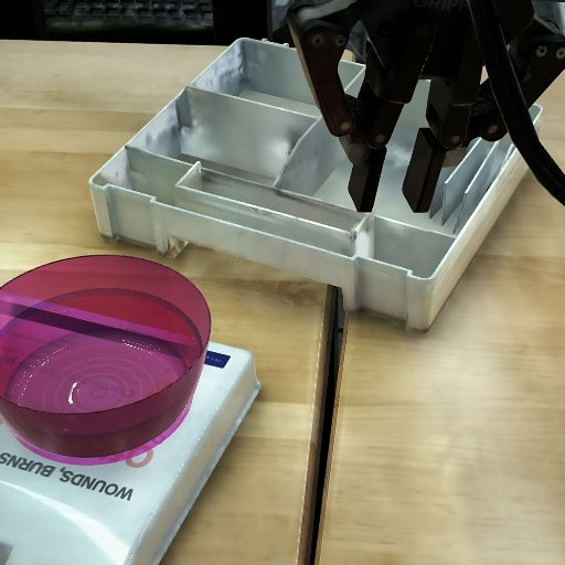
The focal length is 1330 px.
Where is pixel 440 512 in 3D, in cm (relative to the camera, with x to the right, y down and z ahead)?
(7.8, 11.3, 65.2)

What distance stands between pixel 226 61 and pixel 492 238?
0.24 meters

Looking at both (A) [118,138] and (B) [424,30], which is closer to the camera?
(B) [424,30]

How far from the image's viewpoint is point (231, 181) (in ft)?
2.65

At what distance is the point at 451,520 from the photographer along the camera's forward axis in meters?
0.65

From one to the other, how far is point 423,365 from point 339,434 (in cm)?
7.0

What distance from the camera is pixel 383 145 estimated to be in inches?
24.25

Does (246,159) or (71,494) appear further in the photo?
(246,159)

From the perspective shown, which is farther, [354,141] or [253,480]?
[253,480]

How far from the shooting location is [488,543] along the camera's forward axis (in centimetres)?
63.6

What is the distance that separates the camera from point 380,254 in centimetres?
78.8

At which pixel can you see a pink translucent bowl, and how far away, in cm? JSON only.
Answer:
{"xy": [144, 405], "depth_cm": 61.6}

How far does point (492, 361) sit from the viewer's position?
73.6 centimetres

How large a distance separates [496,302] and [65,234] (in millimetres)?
272

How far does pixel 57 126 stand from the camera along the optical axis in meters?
0.94

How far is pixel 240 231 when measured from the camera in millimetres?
770

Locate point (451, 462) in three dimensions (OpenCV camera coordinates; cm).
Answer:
(8.6, 9.2, 67.8)

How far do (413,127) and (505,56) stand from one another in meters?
0.47
